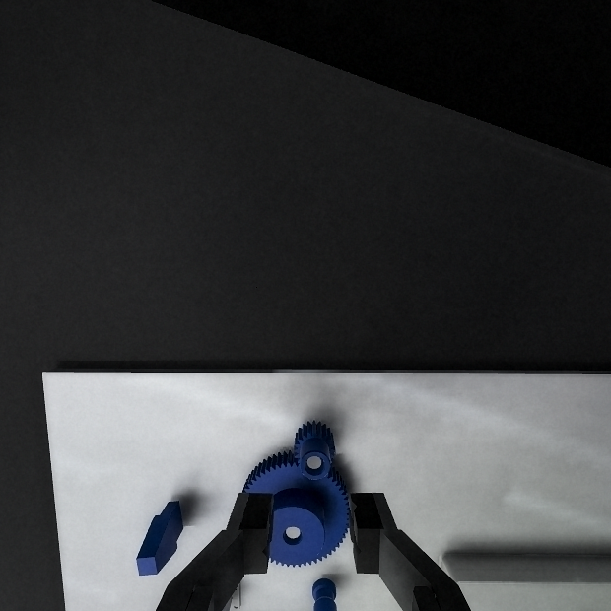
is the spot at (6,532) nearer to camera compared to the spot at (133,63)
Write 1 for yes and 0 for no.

0

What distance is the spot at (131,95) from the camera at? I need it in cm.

Approx. 12.7 cm.

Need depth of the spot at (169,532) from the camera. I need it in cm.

Approx. 12.9 cm.

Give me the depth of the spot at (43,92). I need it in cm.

Approx. 12.8 cm.

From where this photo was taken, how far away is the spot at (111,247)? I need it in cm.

Approx. 13.5 cm.

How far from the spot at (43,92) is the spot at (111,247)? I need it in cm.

Approx. 8.8 cm.

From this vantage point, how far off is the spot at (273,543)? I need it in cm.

Approx. 12.2 cm.

